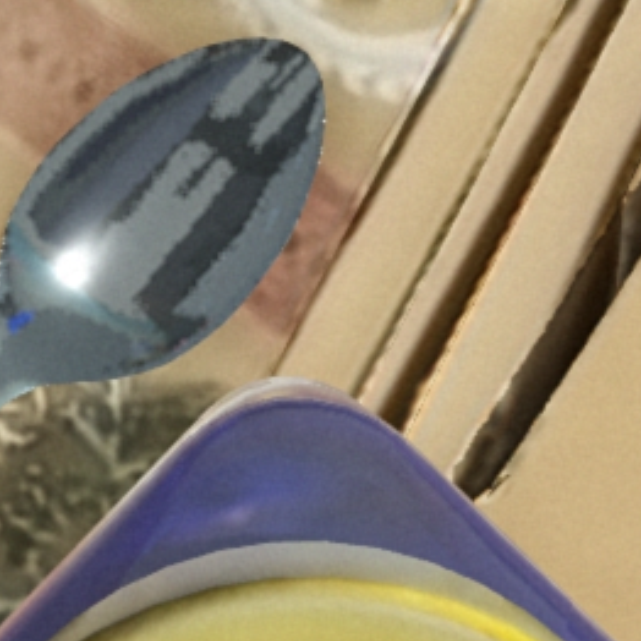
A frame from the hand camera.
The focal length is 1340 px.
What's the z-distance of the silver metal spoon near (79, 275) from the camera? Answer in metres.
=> 0.216 m
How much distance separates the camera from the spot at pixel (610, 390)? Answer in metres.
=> 0.193 m
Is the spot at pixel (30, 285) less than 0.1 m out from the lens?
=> no
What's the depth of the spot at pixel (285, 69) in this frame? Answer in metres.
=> 0.206 m
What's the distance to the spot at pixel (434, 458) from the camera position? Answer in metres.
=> 0.210 m
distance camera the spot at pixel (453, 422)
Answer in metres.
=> 0.210 m
